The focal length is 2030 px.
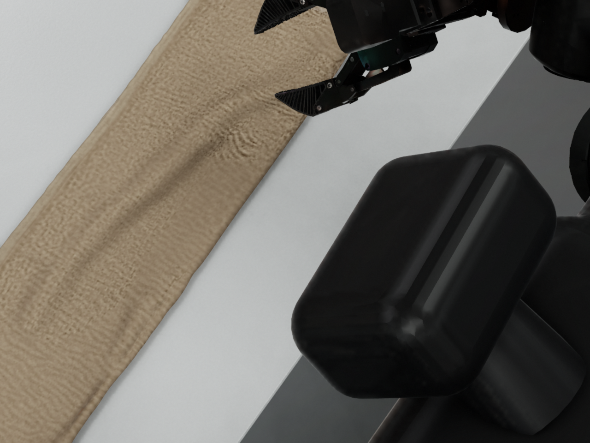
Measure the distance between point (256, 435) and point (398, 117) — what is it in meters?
0.81

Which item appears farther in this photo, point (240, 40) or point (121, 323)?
point (240, 40)

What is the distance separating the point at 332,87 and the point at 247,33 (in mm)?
219

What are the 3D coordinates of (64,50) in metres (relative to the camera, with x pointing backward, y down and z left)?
(-1.988, -0.167, 0.225)

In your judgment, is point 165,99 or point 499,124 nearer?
point 165,99

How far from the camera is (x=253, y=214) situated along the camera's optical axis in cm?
190.0

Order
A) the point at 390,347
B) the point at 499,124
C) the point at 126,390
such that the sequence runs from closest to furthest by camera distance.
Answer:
the point at 390,347 < the point at 126,390 < the point at 499,124

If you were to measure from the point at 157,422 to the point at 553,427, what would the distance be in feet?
2.26

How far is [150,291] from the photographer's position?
6.090ft

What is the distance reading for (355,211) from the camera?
119.2cm

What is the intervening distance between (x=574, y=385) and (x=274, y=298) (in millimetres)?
712

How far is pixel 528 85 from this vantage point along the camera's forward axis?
2891mm

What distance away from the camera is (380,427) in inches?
47.48

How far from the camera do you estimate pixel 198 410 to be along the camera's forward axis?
1.81 metres

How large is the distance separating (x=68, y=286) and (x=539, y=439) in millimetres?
778

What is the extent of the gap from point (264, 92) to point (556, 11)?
0.41 m

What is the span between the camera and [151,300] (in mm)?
1851

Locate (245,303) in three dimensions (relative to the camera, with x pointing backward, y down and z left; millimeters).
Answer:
(-1856, 75, 45)

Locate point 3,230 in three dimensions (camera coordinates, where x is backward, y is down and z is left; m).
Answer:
(-1.893, 0.008, 0.272)

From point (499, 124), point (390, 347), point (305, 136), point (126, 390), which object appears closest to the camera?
point (390, 347)

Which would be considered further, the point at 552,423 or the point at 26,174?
the point at 26,174

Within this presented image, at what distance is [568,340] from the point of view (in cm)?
119.6

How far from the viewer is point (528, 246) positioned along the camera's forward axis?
114.9 cm
